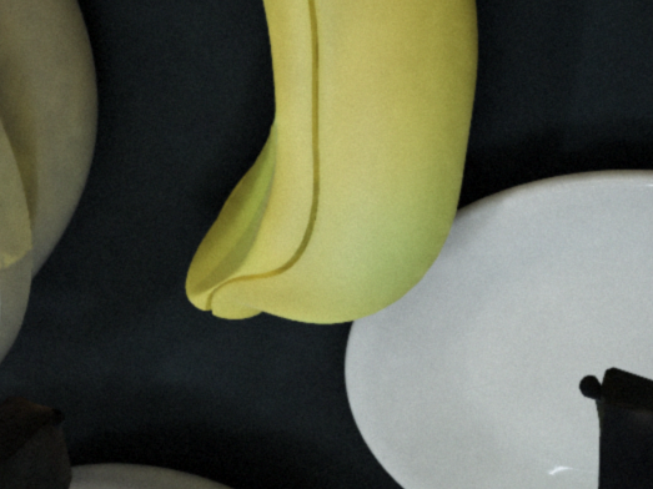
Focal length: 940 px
Quick one: depth of pixel 360,356 (cm)? Return JSON.
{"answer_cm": 18.3}

Quick one: depth of the yellow toy fruit at 356,196 (cm)? Return JSON.
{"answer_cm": 13.3}

Quick one: depth of pixel 175,339 (cm)? Return JSON.
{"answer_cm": 20.7}

Quick one: depth of pixel 346,433 (cm)? Return JSON.
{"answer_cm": 21.4}

Quick one: depth of pixel 292,220 (cm)? Return JSON.
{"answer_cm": 13.8}

Quick one: depth of pixel 619,480 (cm)? Return JSON.
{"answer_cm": 7.7}

